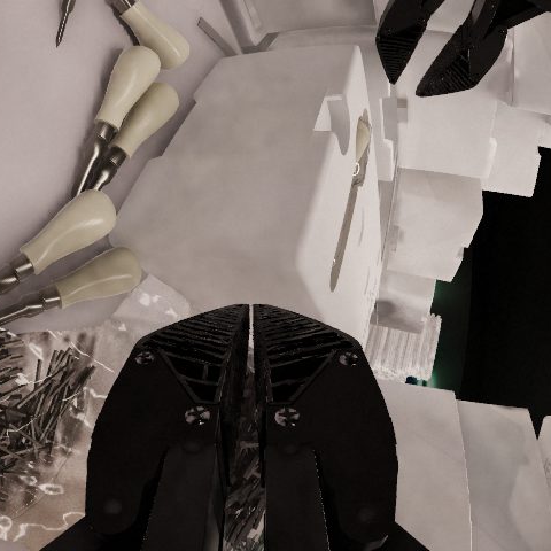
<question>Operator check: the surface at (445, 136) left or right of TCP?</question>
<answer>Right</answer>
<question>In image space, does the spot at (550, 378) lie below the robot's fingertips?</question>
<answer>Yes</answer>
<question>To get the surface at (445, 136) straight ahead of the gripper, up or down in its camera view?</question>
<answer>Up</answer>
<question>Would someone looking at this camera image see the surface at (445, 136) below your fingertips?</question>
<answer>No</answer>
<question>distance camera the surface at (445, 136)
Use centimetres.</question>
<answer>26.9 cm</answer>
